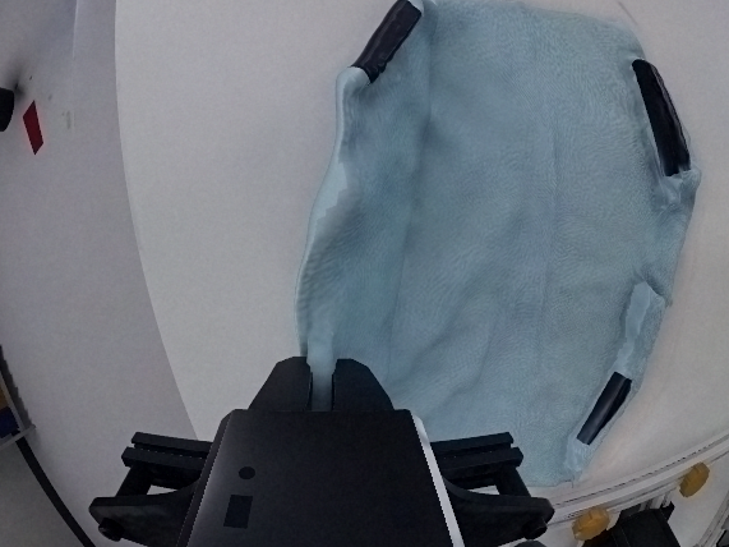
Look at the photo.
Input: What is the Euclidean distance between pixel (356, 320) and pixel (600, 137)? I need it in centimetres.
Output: about 16.1 centimeters
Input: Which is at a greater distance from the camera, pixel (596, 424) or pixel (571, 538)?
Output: pixel (571, 538)
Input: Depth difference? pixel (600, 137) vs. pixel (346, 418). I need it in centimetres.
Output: about 10.5 centimeters
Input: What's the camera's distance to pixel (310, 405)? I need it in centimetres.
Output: about 8.1 centimeters
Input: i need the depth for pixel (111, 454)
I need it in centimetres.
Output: about 128.3 centimeters
